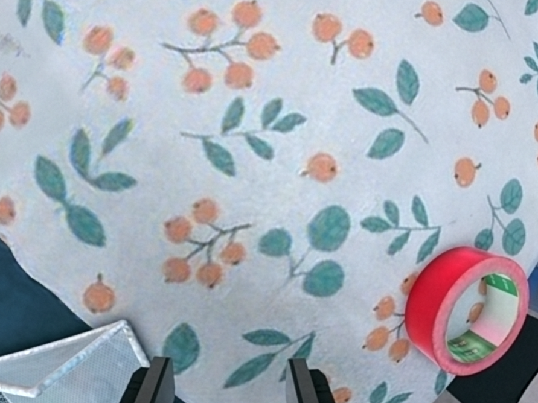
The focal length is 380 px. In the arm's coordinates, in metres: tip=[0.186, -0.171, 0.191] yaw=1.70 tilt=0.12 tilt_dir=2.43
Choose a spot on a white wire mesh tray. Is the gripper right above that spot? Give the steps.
White wire mesh tray: at (78, 362)
Going straight down, the gripper lands at: (218, 283)
Offset right in the picture ~ -0.091 m
Offset up in the picture ~ -0.038 m
Picture right, in the arm's axes = (cos(yaw), sin(yaw)) = (cos(1.70), sin(1.70)) = (-0.129, 0.992)
Picture up, in the arm's axes = (-sin(yaw), cos(yaw)) = (-0.992, -0.129)
Move = offset right * picture right + offset up * picture up = -0.091 * (-0.129, 0.992) + (-0.038) * (-0.992, -0.129) = (0.049, -0.085) m
New position = tip + move = (0.186, -0.171) + (0.049, -0.085) = (0.235, -0.256) m
Distance to move = sqrt(0.049**2 + (-0.085)**2) = 0.098 m
Lined up (within 0.02 m)? 0.098 >= 0.02, so no
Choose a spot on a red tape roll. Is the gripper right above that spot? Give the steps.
Red tape roll: at (451, 278)
Going straight down, the gripper lands at: (218, 283)
Offset right in the picture ~ 0.167 m
Offset up in the picture ~ 0.002 m
Picture right, in the arm's axes = (cos(yaw), sin(yaw)) = (cos(1.70), sin(1.70)) = (-0.129, 0.992)
Picture up, in the arm's axes = (-sin(yaw), cos(yaw)) = (-0.992, -0.129)
Move = offset right * picture right + offset up * picture up = 0.167 * (-0.129, 0.992) + 0.002 * (-0.992, -0.129) = (-0.024, 0.165) m
New position = tip + move = (0.186, -0.171) + (-0.024, 0.165) = (0.162, -0.006) m
Distance to move = sqrt((-0.024)**2 + 0.165**2) = 0.167 m
Lined up (within 0.02 m)? 0.167 >= 0.02, so no
